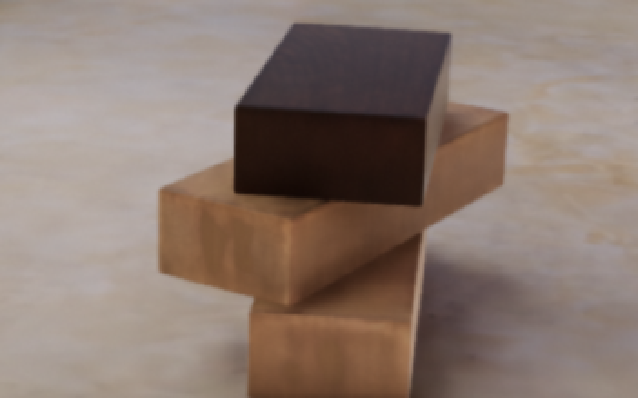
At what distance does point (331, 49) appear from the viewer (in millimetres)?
301

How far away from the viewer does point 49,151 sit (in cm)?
39.0

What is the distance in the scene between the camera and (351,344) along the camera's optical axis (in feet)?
0.864

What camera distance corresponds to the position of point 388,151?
263 mm

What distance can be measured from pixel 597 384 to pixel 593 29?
266 mm

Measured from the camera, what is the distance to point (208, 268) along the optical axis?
271mm

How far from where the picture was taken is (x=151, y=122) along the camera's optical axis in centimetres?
41.5

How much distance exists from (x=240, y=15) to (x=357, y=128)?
0.896 ft

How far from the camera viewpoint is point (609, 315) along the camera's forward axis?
1.006 ft

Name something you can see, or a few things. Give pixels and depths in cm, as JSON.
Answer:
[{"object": "dark brown block", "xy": [317, 84], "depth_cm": 27.8}, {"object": "light wooden block", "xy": [244, 253], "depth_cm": 26.6}]

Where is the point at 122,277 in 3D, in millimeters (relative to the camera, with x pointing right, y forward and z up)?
(-36, 318, -14)

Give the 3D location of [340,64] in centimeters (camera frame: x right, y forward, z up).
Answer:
(0.4, 29.1, 2.3)

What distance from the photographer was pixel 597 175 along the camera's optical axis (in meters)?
0.386

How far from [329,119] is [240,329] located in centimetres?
5.1
